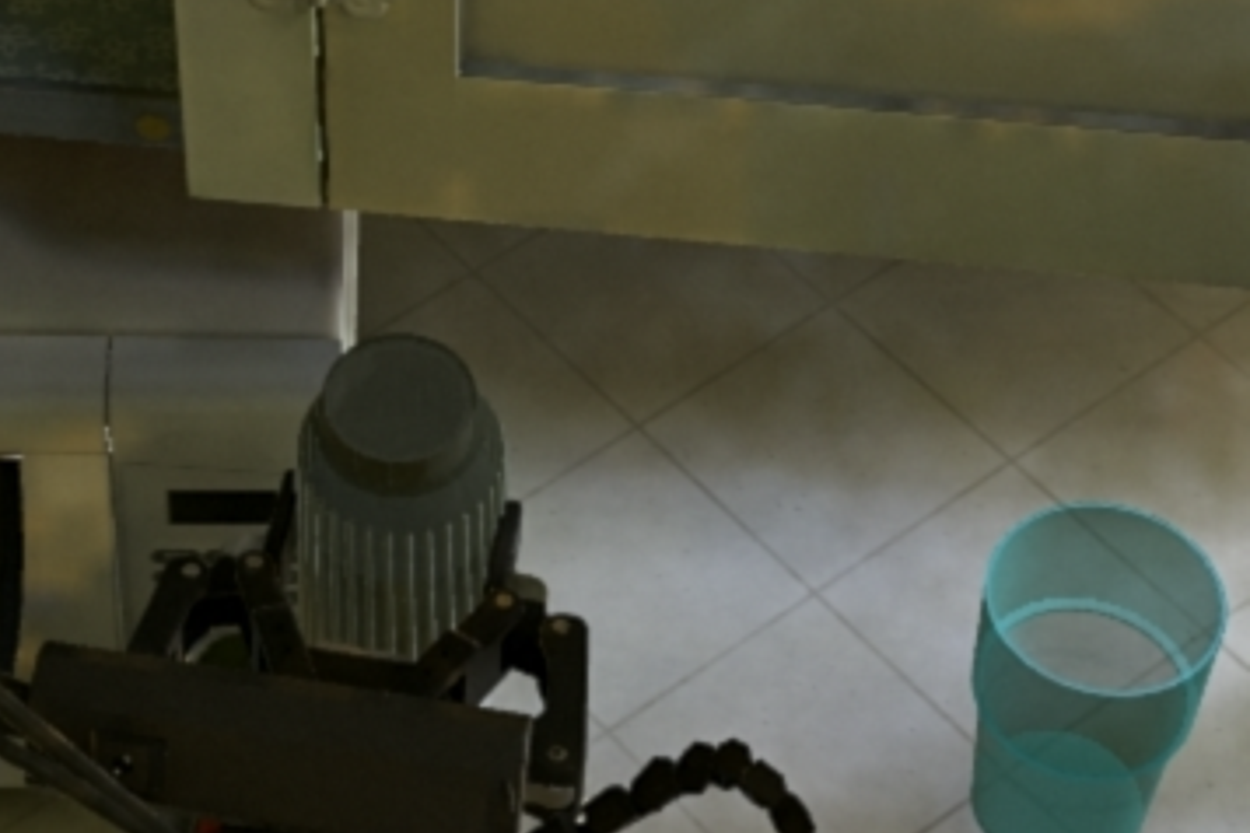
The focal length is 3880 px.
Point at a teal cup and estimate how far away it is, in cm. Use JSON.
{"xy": [1118, 666], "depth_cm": 147.0}
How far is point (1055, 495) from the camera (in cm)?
158.8
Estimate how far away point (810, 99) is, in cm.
118.5
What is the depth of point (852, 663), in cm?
153.8
